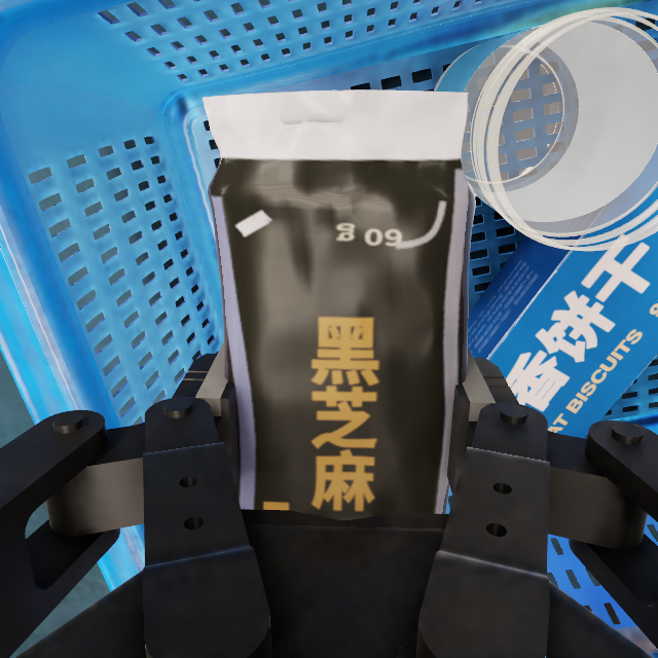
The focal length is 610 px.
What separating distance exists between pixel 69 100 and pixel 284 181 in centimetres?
10.8

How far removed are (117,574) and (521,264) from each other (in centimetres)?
18.5

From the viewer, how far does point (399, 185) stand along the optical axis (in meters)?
0.110

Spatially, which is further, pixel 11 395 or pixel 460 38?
pixel 11 395

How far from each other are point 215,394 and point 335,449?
2.8cm

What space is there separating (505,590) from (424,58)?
0.213 m

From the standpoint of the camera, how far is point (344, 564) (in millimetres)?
78

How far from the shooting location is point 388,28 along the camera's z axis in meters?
0.215

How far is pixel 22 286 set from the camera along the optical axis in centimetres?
16.5

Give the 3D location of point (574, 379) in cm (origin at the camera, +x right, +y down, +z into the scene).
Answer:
(9.2, 1.9, 23.1)

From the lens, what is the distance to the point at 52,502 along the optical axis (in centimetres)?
10.8

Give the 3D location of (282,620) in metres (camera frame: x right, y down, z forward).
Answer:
(-0.005, 0.033, 0.070)

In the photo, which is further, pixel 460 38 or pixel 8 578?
pixel 460 38

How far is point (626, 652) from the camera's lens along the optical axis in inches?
2.62

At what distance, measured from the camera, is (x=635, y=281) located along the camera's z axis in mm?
216

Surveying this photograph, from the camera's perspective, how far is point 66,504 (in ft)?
0.351

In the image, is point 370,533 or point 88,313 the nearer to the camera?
point 370,533

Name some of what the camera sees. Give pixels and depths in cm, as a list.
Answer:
- black wrapped snack (372,179): 11.0 cm
- plastic jar (572,143): 15.7 cm
